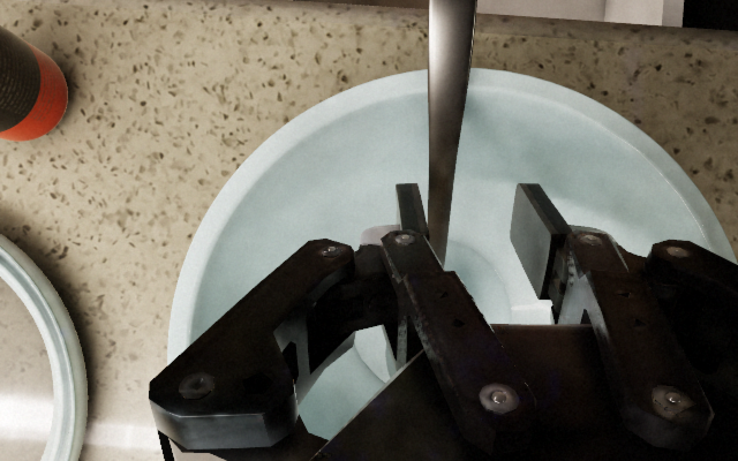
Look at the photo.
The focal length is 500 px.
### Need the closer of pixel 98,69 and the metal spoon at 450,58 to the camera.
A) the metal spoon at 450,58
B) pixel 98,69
A)

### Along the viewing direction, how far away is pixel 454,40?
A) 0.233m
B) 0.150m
B)

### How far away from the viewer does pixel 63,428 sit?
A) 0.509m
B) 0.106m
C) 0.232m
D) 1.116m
C)

